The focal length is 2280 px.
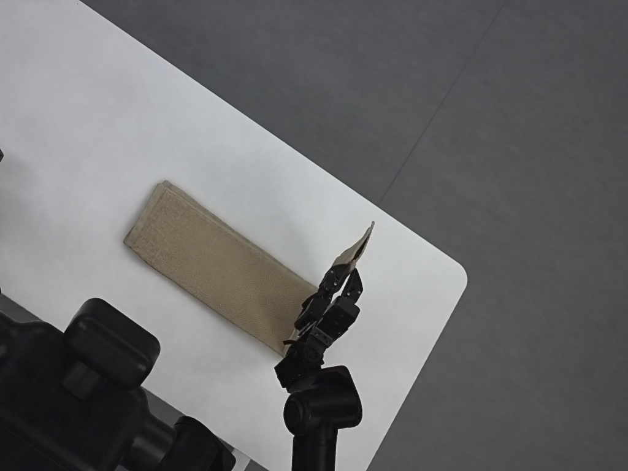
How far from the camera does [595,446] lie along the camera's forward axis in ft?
18.336

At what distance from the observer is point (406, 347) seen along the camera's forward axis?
15.076ft

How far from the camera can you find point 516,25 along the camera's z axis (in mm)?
5838

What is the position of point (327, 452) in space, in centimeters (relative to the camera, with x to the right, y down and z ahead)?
(2.4, 37.5, 392.8)

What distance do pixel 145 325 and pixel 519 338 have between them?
4.757 feet

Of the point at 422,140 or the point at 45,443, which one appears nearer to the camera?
the point at 45,443

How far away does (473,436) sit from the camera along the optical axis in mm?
5476

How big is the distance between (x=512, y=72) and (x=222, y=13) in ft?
2.556

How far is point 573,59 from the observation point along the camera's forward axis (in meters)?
5.874

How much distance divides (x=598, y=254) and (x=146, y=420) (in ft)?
7.343

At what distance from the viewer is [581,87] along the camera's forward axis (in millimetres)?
5859

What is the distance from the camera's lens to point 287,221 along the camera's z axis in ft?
15.007

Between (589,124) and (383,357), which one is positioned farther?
(589,124)

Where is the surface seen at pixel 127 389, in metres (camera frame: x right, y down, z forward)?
(-0.299, 0.247, 3.660)

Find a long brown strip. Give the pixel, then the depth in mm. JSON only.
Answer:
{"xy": [249, 296], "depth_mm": 4486}

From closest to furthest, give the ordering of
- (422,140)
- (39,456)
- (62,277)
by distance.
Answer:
1. (39,456)
2. (62,277)
3. (422,140)

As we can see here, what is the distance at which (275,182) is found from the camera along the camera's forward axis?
458.6cm

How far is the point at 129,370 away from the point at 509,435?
2.040m
